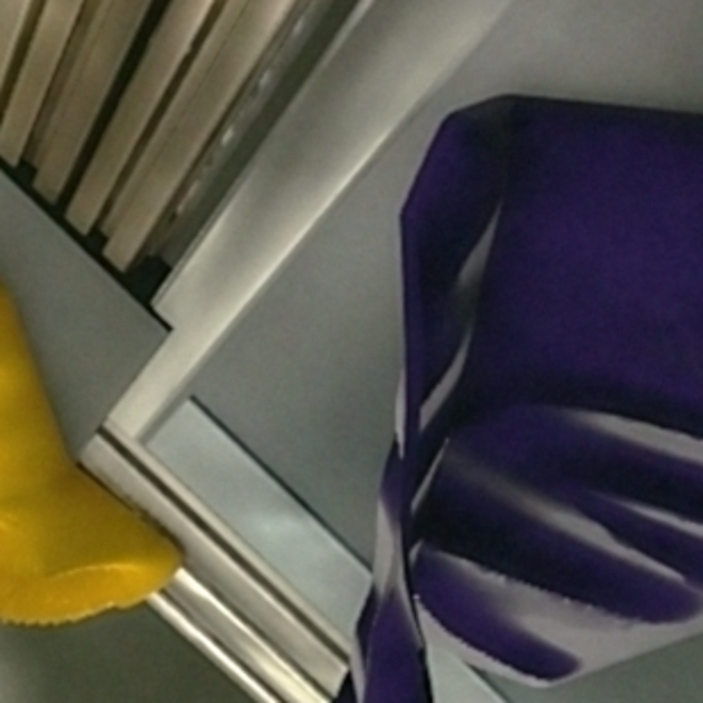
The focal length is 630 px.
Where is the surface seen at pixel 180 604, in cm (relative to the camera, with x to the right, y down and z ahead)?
(-9.3, 13.4, 30.9)

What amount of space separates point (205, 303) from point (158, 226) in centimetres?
3.1

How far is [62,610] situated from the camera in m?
0.272

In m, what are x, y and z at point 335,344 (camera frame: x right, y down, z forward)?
(-0.008, 0.000, 0.208)

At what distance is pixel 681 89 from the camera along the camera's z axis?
6.13 inches

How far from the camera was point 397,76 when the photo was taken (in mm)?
170

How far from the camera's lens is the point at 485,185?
0.148m

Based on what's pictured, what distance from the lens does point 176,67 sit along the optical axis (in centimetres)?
18.8

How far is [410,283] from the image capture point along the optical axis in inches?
4.48

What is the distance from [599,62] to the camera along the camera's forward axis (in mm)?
158

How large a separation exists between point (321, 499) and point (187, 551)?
0.086 m

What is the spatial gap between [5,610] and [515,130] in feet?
0.926

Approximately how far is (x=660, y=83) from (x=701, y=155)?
0.062ft

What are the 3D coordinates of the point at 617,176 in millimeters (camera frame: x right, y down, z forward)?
(59, -39, 159)

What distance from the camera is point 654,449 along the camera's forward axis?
0.183 m

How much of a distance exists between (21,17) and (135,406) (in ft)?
0.446

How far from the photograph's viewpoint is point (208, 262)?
0.209 m
